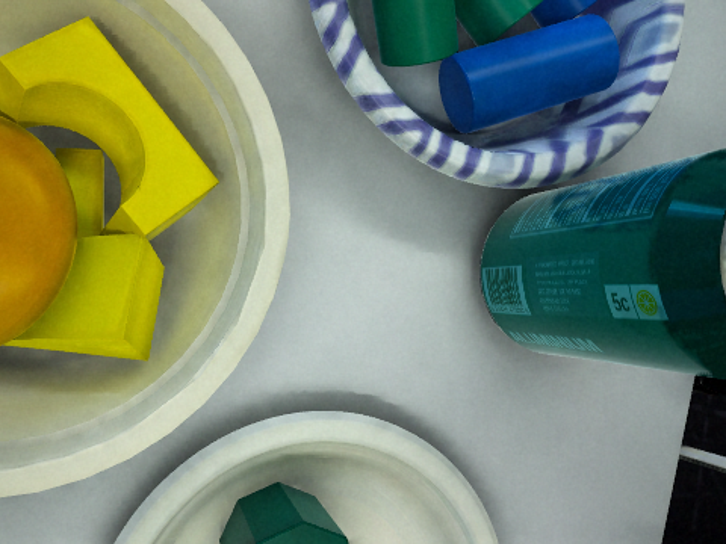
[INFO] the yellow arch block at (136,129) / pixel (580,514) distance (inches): 9.2
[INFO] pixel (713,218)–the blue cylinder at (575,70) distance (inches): 4.0
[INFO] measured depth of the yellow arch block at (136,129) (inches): 7.7
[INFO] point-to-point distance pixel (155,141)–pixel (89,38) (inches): 1.4
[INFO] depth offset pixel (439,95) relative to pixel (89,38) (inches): 3.2
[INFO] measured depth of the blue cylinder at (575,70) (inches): 9.9
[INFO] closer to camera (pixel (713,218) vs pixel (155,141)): pixel (713,218)
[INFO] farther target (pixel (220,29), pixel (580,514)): pixel (580,514)
